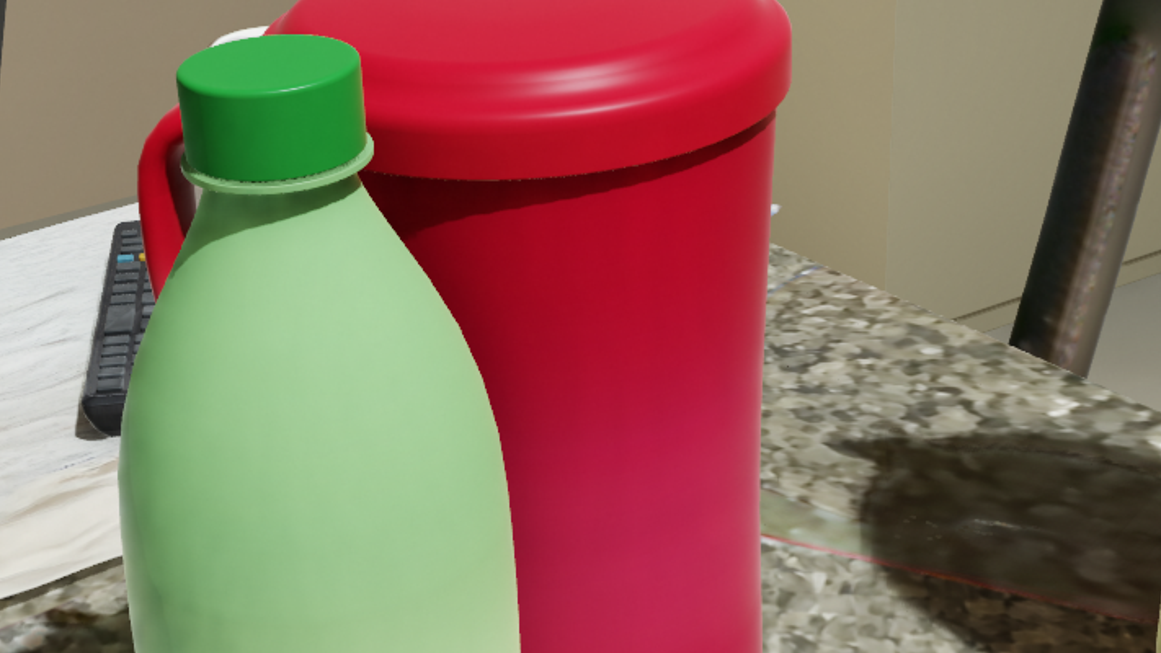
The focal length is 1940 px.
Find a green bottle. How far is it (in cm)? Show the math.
Pixel: (307, 577)
Edge pixels: (122, 558), (511, 523)
Size in the image = √((511 - 122)² + (558 - 523)²) = 391 px
Real size ≈ 6.7 cm
Distance from the camera = focal length × real size / size in the image = 1940 × 6.7 / 391 = 33.2 cm
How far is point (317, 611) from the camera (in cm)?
31.6
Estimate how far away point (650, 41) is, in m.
0.359
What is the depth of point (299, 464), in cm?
31.0
